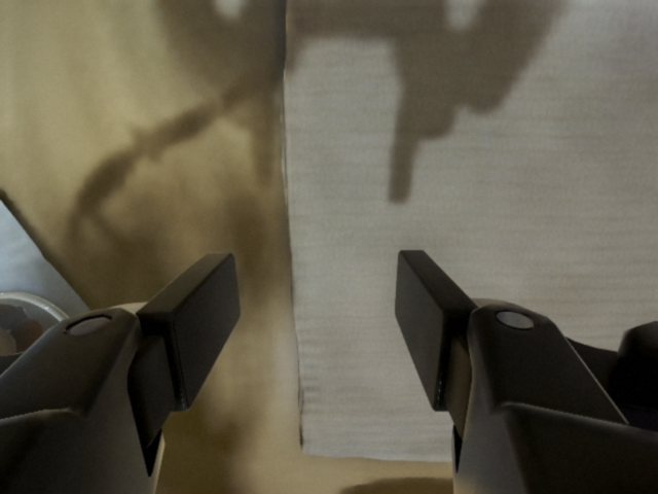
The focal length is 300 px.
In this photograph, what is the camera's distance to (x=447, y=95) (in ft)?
0.360

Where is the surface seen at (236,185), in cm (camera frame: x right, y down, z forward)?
(-3.9, -2.6, 12.6)

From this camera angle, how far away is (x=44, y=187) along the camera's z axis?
0.126 metres

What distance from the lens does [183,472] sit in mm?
170

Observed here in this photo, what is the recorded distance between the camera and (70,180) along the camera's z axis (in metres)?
0.125

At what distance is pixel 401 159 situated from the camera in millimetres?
116

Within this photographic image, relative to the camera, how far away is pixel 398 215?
121mm

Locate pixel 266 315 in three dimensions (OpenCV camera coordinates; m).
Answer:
(-0.030, 0.033, 0.143)

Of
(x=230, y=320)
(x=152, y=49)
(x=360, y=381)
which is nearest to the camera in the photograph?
(x=230, y=320)

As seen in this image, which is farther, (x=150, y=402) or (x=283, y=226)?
(x=283, y=226)

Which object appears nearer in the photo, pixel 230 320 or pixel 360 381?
pixel 230 320

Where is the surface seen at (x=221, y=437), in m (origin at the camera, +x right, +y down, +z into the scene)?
(-0.059, 0.104, 0.164)

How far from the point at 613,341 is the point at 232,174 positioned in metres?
0.188

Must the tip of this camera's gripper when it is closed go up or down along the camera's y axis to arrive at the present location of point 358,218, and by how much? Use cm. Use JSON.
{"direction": "up", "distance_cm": 2.1}

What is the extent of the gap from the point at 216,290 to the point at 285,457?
0.143 metres

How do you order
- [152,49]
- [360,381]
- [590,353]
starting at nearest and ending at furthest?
[590,353] → [152,49] → [360,381]

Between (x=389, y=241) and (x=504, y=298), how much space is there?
0.059 metres

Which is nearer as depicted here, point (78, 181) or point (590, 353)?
point (590, 353)

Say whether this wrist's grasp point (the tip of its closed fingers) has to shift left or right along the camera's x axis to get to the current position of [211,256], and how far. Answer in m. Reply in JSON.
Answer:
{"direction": "left", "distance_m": 0.028}

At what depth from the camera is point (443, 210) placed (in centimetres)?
12.1

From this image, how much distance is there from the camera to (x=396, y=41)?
105 millimetres

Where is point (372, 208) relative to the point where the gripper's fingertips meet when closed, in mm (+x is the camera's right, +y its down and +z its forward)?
(21, -26, 29)

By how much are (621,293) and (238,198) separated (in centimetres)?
17.3

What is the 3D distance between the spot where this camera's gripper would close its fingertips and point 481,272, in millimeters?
78

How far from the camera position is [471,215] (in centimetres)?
12.2

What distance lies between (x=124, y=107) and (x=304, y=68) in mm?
73

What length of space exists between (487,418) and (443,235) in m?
0.102
